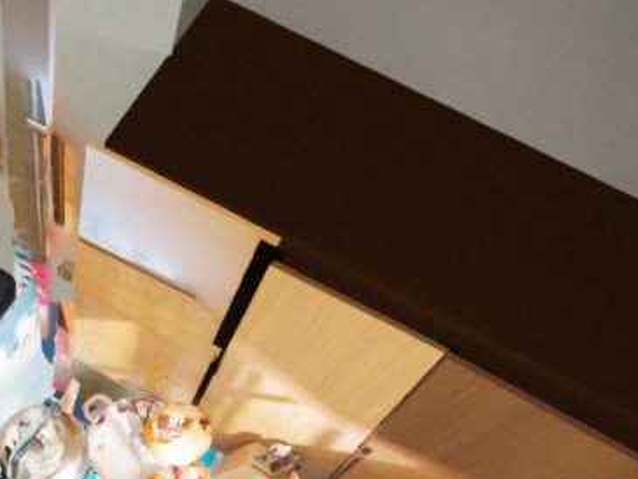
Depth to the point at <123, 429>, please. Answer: Maybe 1.98m.
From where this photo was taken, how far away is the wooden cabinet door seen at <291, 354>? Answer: That's 1.56m.
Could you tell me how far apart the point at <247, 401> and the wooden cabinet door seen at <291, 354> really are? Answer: That's roughly 0.30m.
